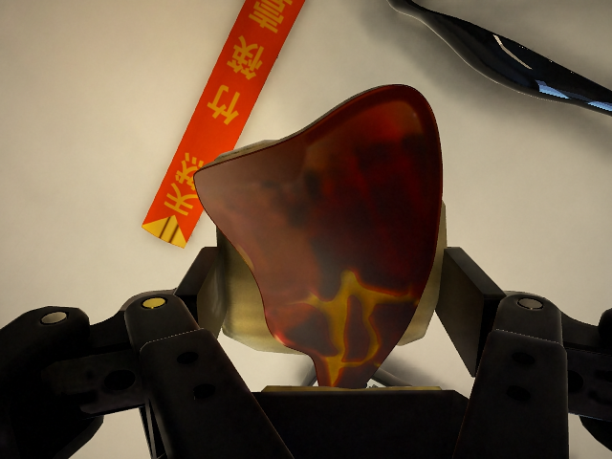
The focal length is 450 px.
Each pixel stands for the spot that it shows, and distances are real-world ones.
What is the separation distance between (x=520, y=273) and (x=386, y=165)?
0.607ft

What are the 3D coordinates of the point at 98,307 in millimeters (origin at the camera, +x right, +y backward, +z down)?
(-126, -271, 47)

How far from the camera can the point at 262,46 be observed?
0.224 meters

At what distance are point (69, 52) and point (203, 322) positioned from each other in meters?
0.193

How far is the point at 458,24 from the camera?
20.1 cm

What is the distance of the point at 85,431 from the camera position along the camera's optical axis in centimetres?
9.1

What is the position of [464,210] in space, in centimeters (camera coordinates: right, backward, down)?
(8.9, -25.2, -1.1)

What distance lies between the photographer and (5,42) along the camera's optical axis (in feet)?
0.753

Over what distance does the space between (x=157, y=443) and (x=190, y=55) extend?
204 millimetres

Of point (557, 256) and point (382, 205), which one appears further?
point (557, 256)

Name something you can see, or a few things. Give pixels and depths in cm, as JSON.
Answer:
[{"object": "toy steak", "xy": [318, 262], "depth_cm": 12.4}]

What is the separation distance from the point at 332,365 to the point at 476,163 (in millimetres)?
159

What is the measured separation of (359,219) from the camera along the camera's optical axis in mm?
120

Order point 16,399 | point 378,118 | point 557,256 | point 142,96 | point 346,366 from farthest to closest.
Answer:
point 557,256 > point 142,96 > point 346,366 > point 378,118 > point 16,399

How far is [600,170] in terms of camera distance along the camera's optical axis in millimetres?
245

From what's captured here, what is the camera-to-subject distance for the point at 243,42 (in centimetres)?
22.4

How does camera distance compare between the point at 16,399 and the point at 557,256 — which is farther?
the point at 557,256

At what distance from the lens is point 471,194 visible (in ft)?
0.819
